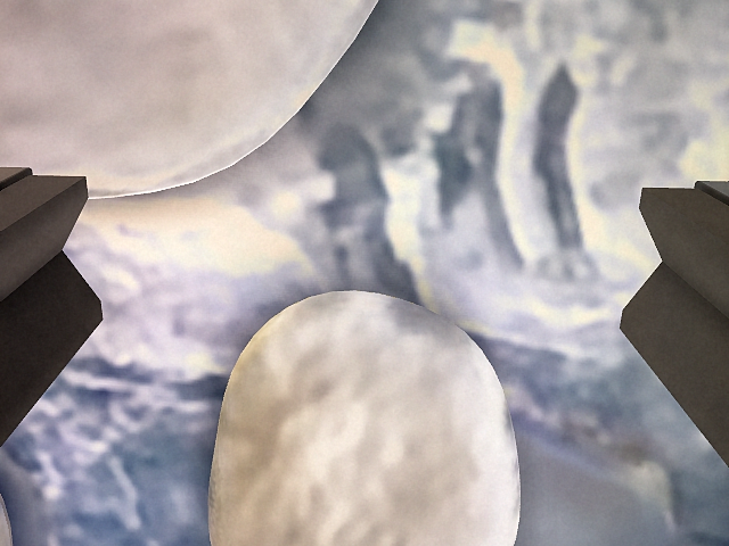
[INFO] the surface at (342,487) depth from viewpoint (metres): 0.16
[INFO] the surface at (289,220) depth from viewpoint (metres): 0.17
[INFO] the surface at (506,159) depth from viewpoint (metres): 0.16
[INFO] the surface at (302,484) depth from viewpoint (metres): 0.16
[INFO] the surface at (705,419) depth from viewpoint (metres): 0.08
